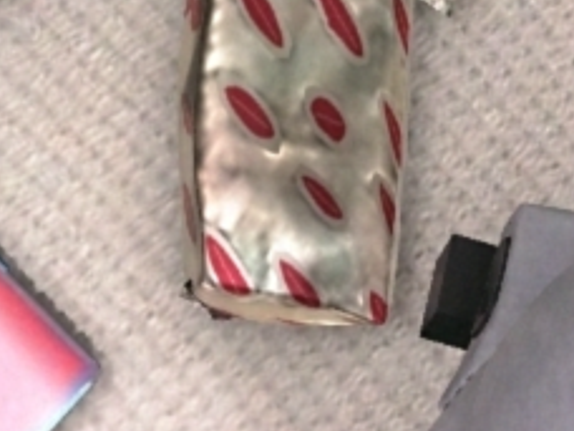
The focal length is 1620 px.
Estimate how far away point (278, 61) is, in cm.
59.0
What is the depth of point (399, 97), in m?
0.599
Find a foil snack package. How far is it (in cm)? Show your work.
Pixel: (263, 51)
Edge pixels: (176, 88), (407, 126)
Span in pixels = √((407 − 176)² + (126 − 88)²) = 234 px
Physical span ≈ 8.7 cm
Distance = focal length × physical span ÷ span in pixels = 1620 × 8.7 ÷ 234 = 60.2 cm
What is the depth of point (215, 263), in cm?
57.8
